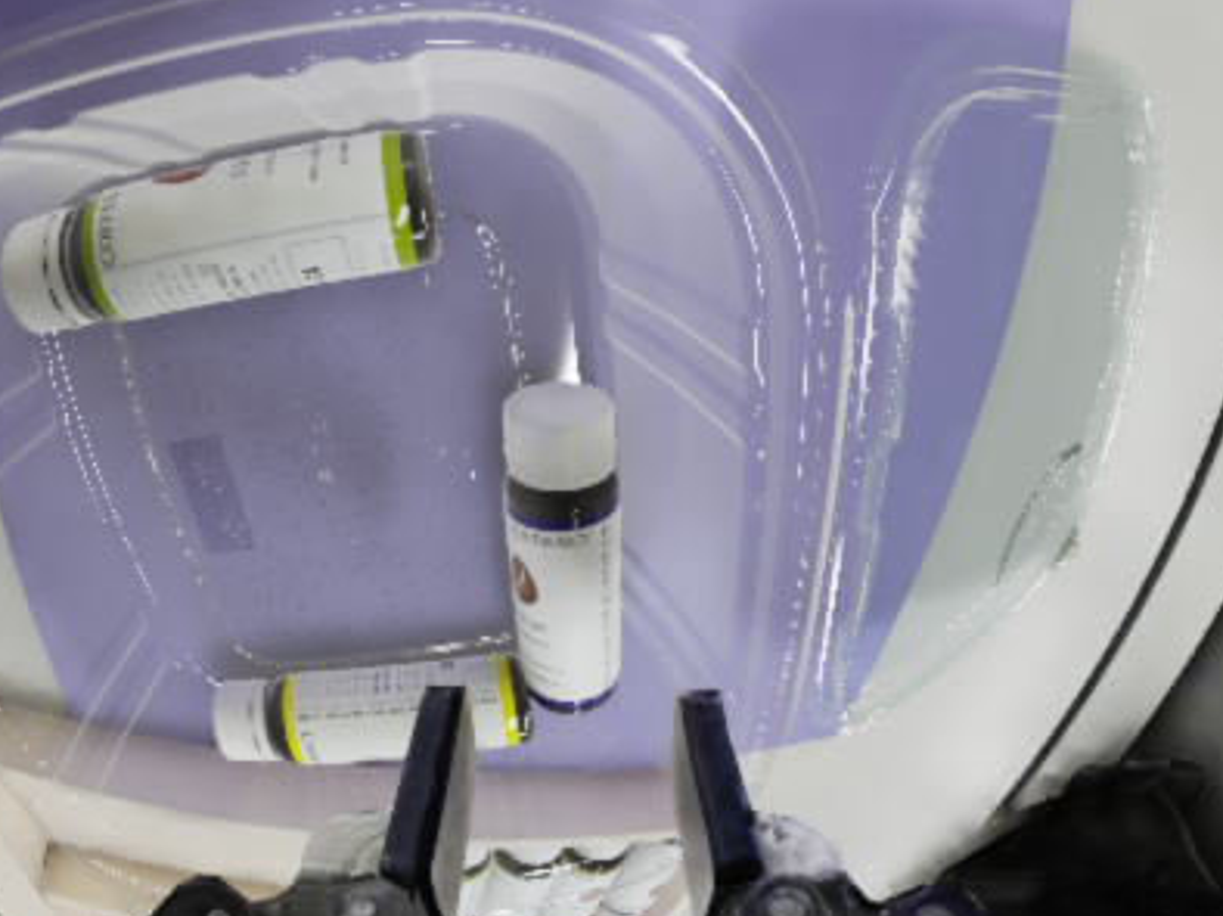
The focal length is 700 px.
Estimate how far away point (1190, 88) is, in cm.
15.4
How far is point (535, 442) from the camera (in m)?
0.125
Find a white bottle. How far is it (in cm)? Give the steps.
Position in the image: (578, 675)
Edge pixels: (512, 591), (620, 591)
Size in the image = 620 - 512 = 108 px
Real size: about 2.3 cm
Depth = focal length * real size / size in the image = 700 * 2.3 / 108 = 14.9 cm
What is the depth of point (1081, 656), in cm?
26.6
